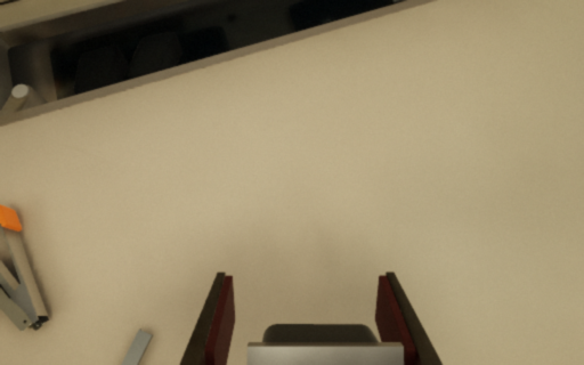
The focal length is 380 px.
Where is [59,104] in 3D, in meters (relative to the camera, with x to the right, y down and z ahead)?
(-0.197, -0.066, 0.325)

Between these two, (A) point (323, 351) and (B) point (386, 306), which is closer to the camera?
(A) point (323, 351)

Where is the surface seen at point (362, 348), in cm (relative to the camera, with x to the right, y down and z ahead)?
(1.2, 2.9, 6.6)

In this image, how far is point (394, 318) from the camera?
0.14 m

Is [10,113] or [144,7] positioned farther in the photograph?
[144,7]

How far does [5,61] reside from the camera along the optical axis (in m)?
0.38

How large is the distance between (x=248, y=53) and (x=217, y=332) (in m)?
0.27

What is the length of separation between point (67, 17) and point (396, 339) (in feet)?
1.40

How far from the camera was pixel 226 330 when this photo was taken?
145mm

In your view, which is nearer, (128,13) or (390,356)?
(390,356)

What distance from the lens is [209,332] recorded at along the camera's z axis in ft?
0.42

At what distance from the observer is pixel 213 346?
0.404 feet

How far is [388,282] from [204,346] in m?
0.07

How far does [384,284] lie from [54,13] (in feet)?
1.00

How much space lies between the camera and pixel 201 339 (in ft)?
0.41

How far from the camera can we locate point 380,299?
15.7cm

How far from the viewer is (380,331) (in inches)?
6.20
